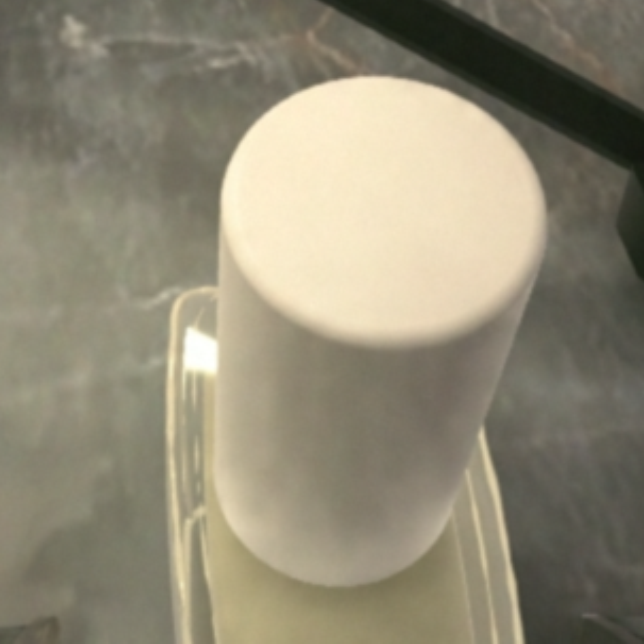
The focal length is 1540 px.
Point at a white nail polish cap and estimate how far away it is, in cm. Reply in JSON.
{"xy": [347, 230], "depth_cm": 7.1}
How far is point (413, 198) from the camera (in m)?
0.072
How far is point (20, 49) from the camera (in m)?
0.169
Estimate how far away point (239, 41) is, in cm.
16.9
